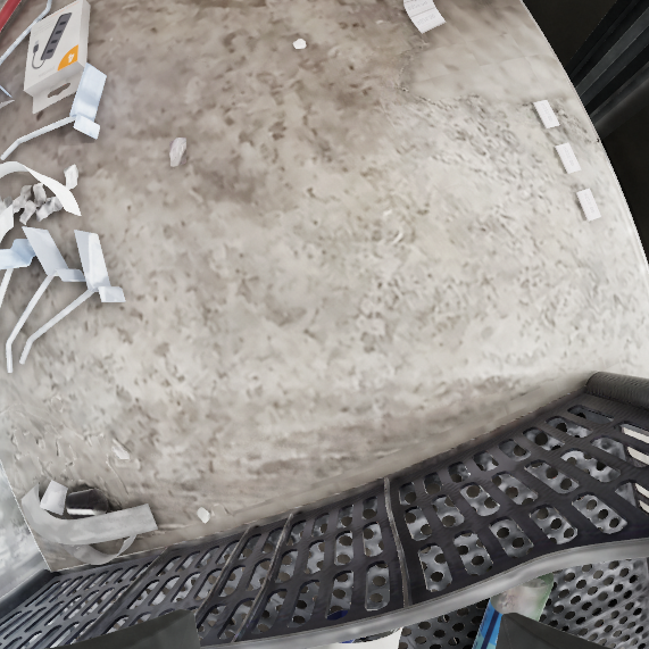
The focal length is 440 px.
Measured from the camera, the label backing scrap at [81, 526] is 0.260 metres away.
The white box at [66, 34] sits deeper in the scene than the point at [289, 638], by 0.150 metres.
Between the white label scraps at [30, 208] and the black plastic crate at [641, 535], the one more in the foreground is the black plastic crate.
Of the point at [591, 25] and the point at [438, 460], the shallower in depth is the point at [438, 460].
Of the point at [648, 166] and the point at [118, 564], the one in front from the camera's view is the point at [118, 564].
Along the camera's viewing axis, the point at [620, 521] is 0.240 metres out.
